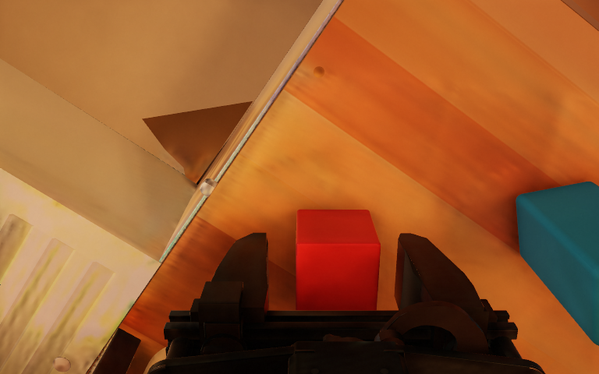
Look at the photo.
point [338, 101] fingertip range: 2.3 inches
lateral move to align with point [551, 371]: right: 3.8 inches
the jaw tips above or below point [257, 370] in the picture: above
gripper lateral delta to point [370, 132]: right: 0.5 inches
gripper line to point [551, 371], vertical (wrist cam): down: 2.4 inches
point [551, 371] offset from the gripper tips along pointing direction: 0.7 inches
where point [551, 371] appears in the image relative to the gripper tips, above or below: below
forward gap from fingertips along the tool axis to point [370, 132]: 0.7 inches
